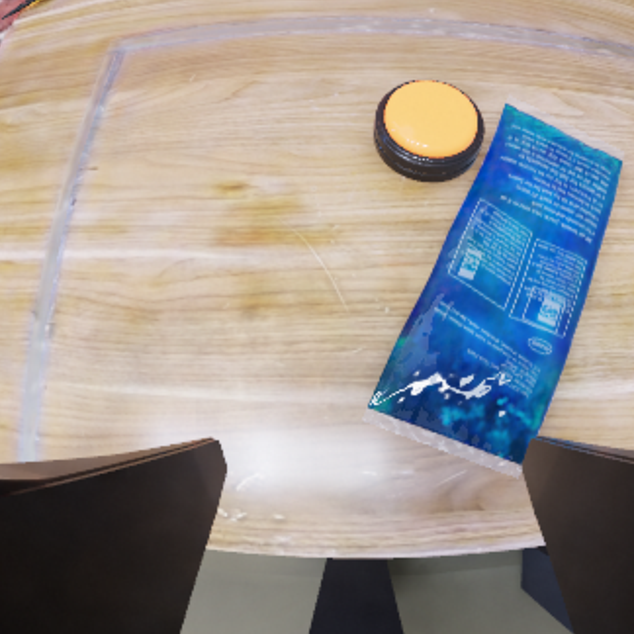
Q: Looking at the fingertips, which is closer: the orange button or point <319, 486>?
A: Point <319, 486>.
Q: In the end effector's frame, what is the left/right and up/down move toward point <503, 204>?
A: Right by 10.3cm / down by 3.1cm.
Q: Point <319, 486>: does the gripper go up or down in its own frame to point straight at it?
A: Down.
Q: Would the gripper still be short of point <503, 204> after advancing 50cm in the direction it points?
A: No.
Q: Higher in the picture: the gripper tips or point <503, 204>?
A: Point <503, 204>.
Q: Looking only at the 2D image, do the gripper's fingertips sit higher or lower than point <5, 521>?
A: Higher.
